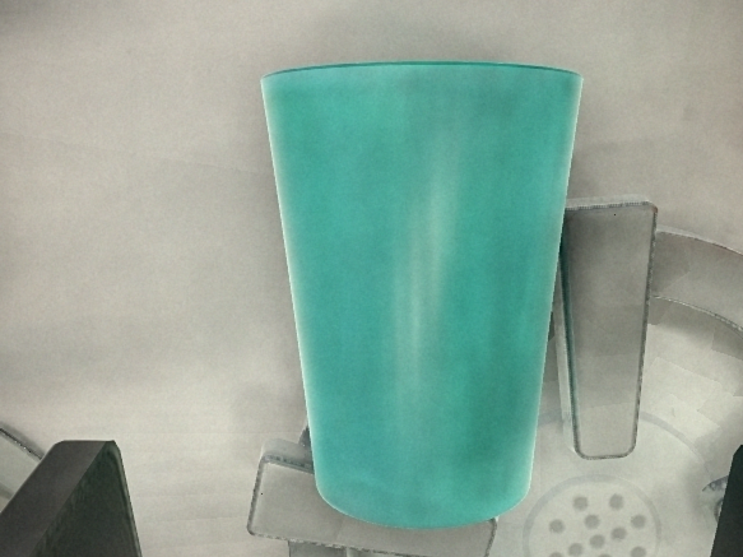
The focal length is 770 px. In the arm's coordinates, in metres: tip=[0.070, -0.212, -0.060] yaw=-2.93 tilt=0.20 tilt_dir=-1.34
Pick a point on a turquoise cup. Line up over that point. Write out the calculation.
Turquoise cup: at (416, 176)
Where the gripper would land: (427, 427)
Offset right in the picture ≈ -0.002 m
Offset up in the picture ≈ 0.035 m
Picture right, in the arm's axes = (cos(yaw), sin(yaw)) = (cos(-2.93), sin(-2.93)) = (-0.978, -0.210)
Picture up, in the arm's axes = (-sin(yaw), cos(yaw)) = (0.210, -0.978)
Move = offset right · picture right + offset up · picture up = -0.002 · (-0.978, -0.210) + 0.035 · (0.210, -0.978) = (0.009, -0.034) m
Goal = tip + move = (0.070, -0.212) + (0.009, -0.034) = (0.079, -0.246) m
Distance to move = √(0.009² + (-0.034)²) = 0.035 m
Lined up already (within 0.02 m)? 0.035 ≥ 0.02, so no
